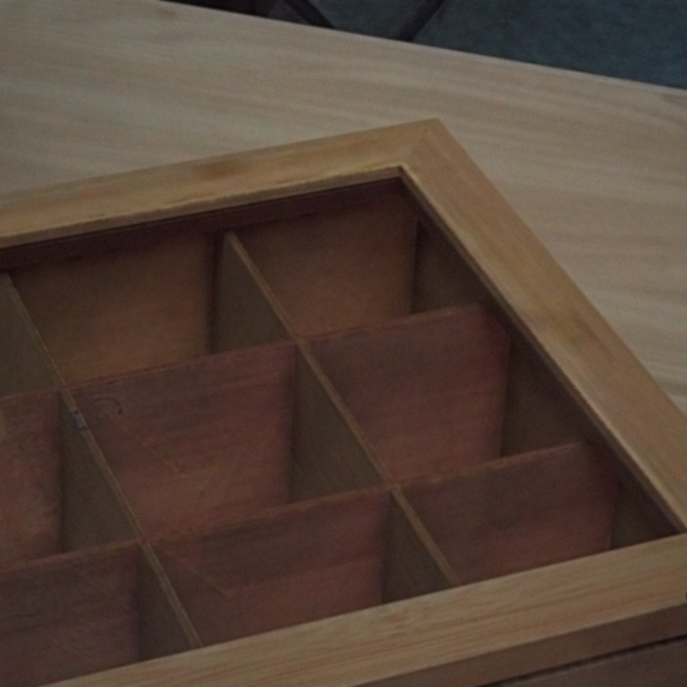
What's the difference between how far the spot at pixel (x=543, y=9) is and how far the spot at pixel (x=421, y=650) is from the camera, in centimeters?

169.5

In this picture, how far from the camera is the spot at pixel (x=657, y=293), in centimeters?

90.1

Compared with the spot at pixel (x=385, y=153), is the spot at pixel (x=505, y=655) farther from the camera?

No

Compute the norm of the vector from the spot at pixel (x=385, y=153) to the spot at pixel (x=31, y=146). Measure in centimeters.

20.4

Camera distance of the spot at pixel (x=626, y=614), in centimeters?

63.3

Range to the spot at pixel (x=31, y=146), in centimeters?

96.0

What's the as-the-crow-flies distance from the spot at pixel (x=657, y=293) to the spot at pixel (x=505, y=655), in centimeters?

29.9

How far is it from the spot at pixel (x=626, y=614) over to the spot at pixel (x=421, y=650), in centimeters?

5.2

